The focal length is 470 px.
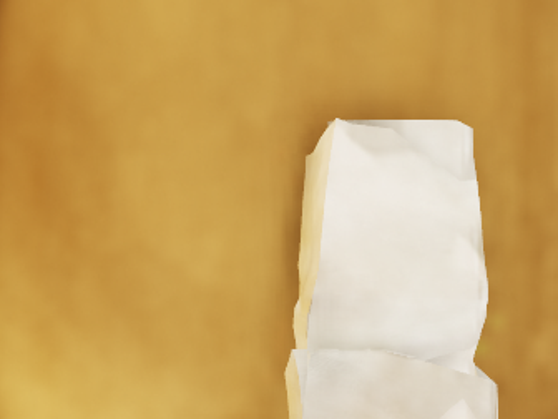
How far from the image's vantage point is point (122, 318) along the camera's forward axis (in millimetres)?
139

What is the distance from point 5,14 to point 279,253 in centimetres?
12.0

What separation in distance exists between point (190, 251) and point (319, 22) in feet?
0.27

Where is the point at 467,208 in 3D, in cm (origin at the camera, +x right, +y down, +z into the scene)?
(4.5, 0.0, 10.7)

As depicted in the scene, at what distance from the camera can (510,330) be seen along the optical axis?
158 mm

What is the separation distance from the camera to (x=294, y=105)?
0.14m

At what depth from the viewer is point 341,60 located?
0.472 feet

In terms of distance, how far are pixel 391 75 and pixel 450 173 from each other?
4.9cm

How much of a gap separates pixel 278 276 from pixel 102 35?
3.66 inches

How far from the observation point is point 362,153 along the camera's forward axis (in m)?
0.11

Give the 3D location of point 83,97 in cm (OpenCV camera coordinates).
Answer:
(-6.1, -3.3, 13.4)

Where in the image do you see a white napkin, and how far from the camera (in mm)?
(397, 188), 107 mm

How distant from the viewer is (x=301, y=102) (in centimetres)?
14.3

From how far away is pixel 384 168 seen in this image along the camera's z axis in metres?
0.11

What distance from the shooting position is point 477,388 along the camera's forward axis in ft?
0.29
